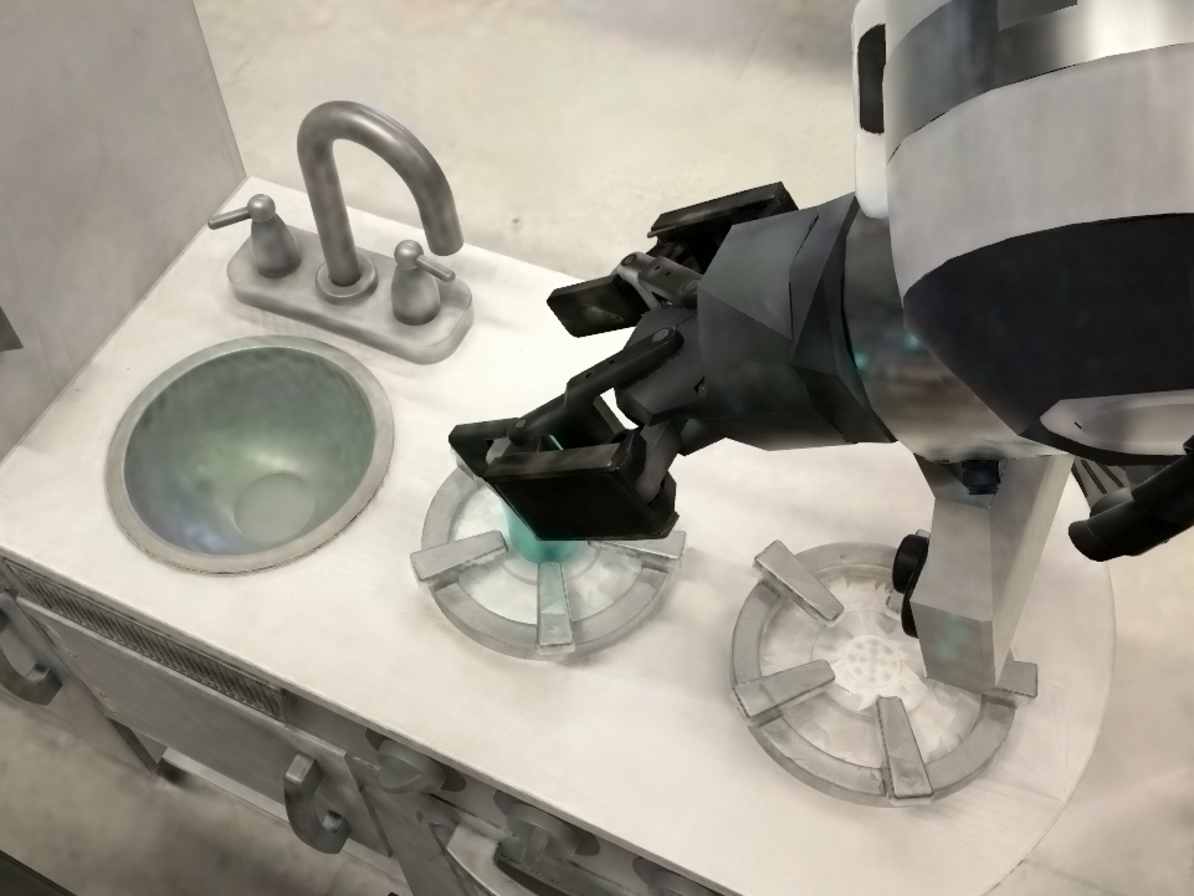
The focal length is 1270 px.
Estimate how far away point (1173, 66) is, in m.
0.189
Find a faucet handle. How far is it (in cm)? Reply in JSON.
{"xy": [419, 297], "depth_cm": 73.2}
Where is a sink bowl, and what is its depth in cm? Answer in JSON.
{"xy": [225, 435], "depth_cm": 78.4}
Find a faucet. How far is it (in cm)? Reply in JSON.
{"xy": [409, 160], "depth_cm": 63.4}
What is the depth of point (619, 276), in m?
0.483
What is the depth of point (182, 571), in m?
0.676
